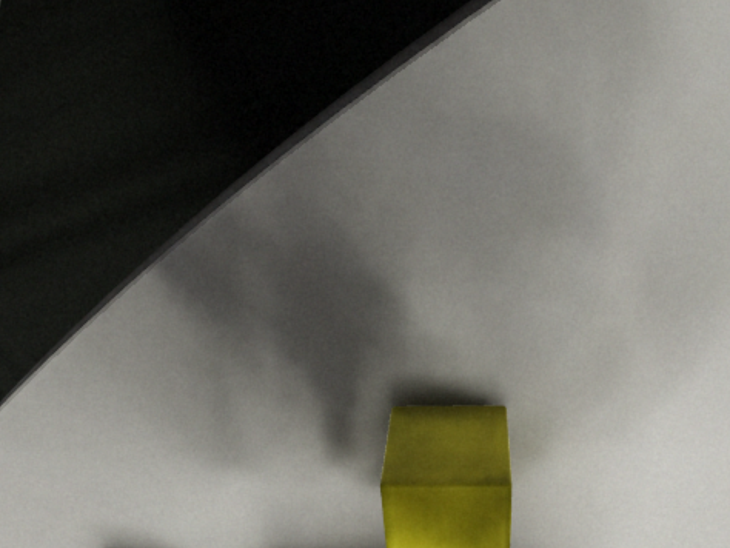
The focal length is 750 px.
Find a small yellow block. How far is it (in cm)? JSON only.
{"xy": [421, 505], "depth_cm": 17.0}
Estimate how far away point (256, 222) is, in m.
0.165
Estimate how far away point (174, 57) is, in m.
0.805
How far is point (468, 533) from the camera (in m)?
0.175
